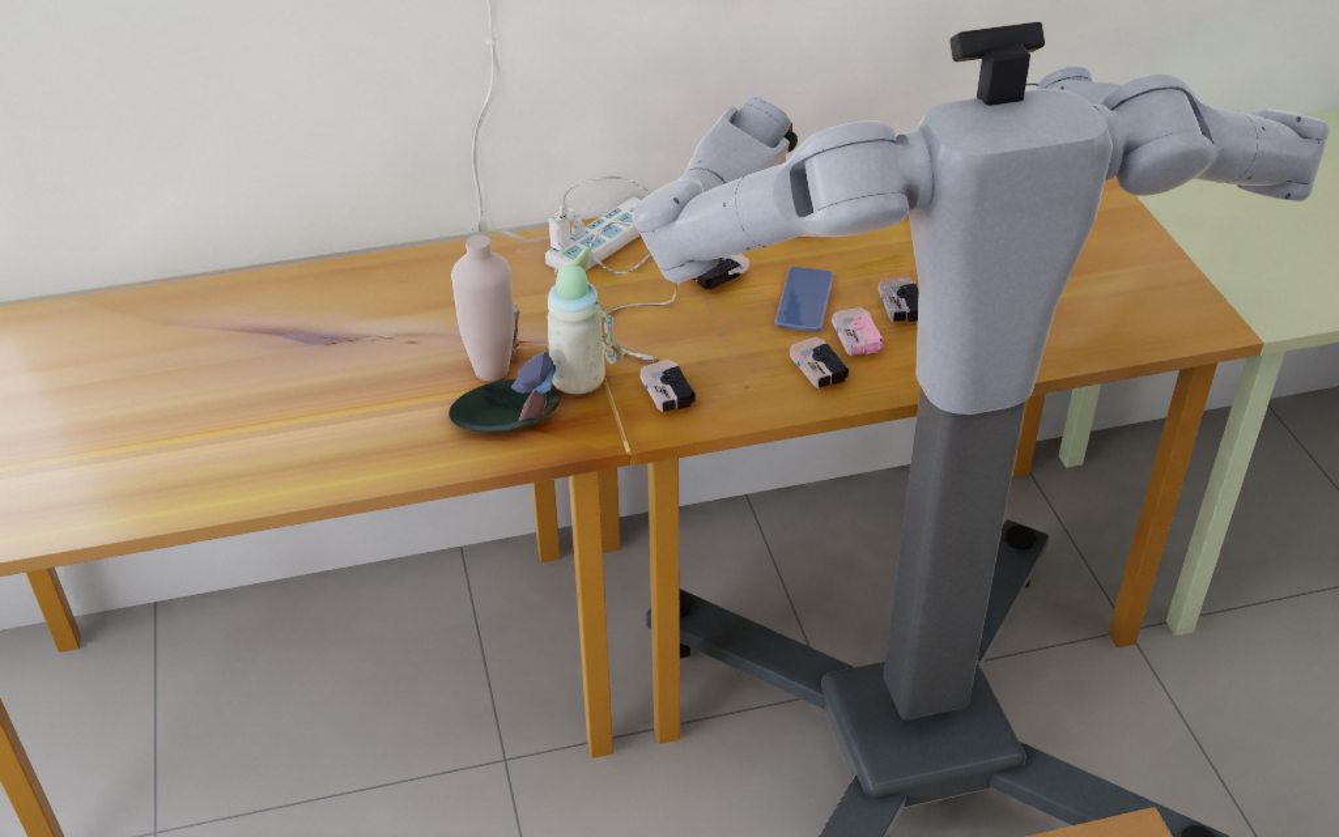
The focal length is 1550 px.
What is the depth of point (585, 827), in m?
2.63
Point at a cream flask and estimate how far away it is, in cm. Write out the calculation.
Pixel: (573, 293)
Endpoints: (547, 332), (607, 313)
Span in pixels = sqrt((607 - 547)^2 + (332 - 313)^2) = 63 px
True span ≈ 9.6 cm
Distance = focal length * true span / span in pixels = 1550 * 9.6 / 63 = 236.2 cm
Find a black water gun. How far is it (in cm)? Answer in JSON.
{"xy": [661, 378], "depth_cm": 230.2}
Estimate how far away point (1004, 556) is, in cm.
290.2
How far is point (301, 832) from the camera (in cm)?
262.3
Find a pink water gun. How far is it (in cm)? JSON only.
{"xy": [854, 335], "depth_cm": 238.2}
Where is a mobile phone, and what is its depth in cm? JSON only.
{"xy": [803, 306], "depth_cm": 246.4}
